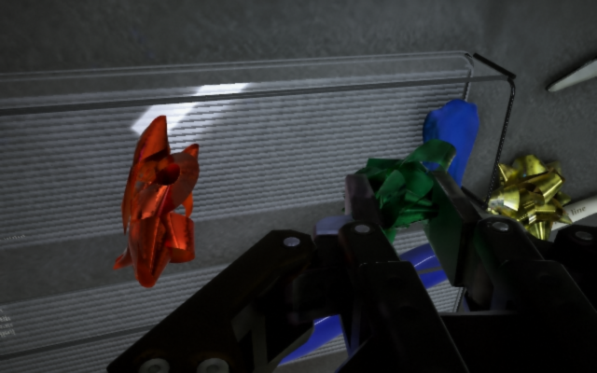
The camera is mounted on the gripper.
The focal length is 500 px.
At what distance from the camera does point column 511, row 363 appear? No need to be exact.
9 centimetres
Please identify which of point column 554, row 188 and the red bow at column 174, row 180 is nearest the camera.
the red bow at column 174, row 180
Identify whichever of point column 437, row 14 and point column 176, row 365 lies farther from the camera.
point column 437, row 14
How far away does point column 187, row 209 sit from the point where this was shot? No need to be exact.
20 centimetres
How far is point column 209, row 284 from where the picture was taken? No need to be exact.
10 centimetres
